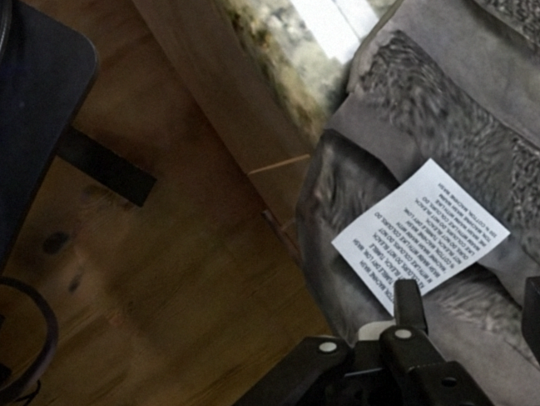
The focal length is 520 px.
Query: Is the spot at [28, 77] less than 0.8 meters from the camera?
Result: Yes
Query: Need depth of the spot at [398, 235] from the camera. [meters] Digits only.
Result: 0.212
Query: Now determine: the spot at [374, 186] or the spot at [423, 378], which is farther from the camera?
Result: spot at [374, 186]
Query: depth of the spot at [215, 202]
[meters] Digits only.
Result: 1.043
Query: How far from the camera would you say the spot at [133, 137] is? [meters] Digits only.
Result: 1.016
